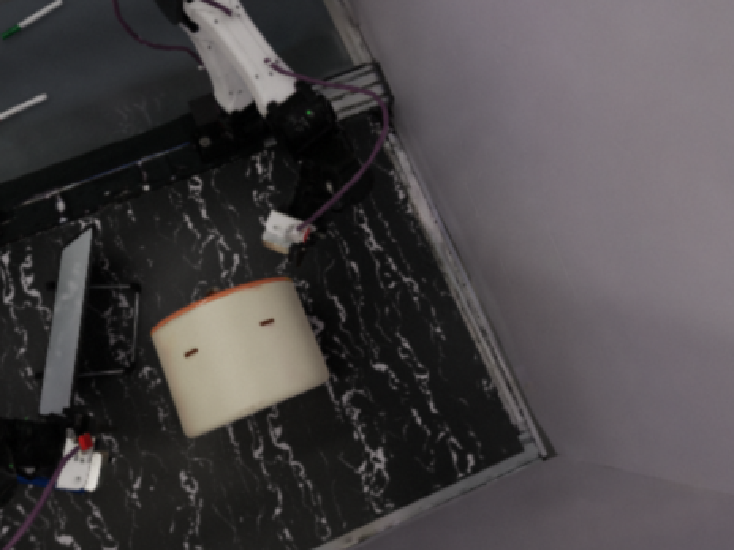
**Question:** From the camera, how far is the cream drum at column 228, row 378 in cm? Digits only.
**Answer:** 82.3

**Question:** From the camera, how far is the whiteboard at column 78, row 271 in cm? Digits only.
**Answer:** 93.9

**Question:** From the camera, how far is the surface at column 138, row 452 in cm? Digits only.
**Answer:** 102.9

**Question:** From the camera, how far is the surface at column 706, row 231 in cm? Digits only.
**Answer:** 57.2

**Question:** From the camera, how far is the surface at column 339, row 444 in cm? Digits only.
**Answer:** 106.2

**Question:** From the camera, how far is the surface at column 519, row 471 in cm? Digits only.
**Answer:** 108.8

